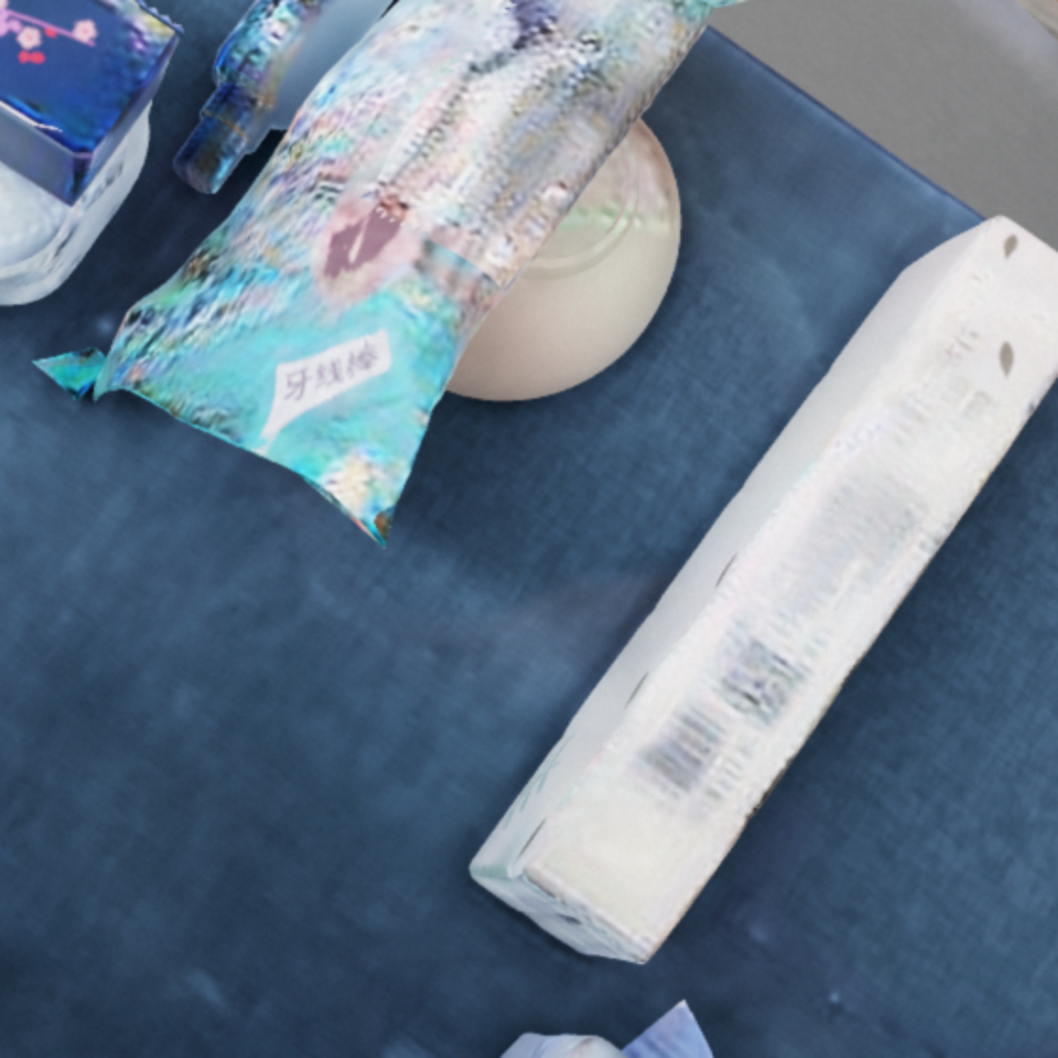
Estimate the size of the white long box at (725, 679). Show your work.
Actual size ≈ 27.3 cm
Endpoints: (547, 931), (1039, 239)
Apparent size = √((1039 - 547)² + (931 - 239)²) = 849 px
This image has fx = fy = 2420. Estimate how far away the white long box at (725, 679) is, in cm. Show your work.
Distance from the camera = focal length · actual size / apparent size = 2420 · 27.3 / 849 = 77.8 cm
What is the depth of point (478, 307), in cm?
70.4
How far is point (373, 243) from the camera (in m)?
0.705
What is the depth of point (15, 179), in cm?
68.4
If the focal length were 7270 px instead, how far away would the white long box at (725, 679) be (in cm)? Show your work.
Distance from the camera = focal length · actual size / apparent size = 7270 · 27.3 / 849 = 233.8 cm
